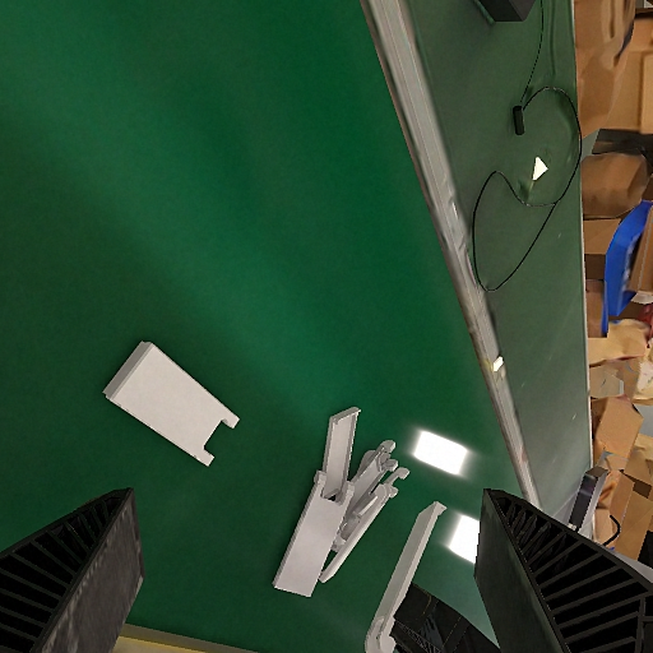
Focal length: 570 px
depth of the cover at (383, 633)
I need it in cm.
35.9 cm
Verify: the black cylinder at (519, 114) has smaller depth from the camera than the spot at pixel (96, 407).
No
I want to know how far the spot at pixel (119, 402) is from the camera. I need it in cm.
30.9 cm
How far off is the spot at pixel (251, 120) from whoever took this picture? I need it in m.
0.343 m
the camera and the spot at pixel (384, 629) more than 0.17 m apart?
Yes
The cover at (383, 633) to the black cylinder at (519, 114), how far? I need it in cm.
50.2 cm
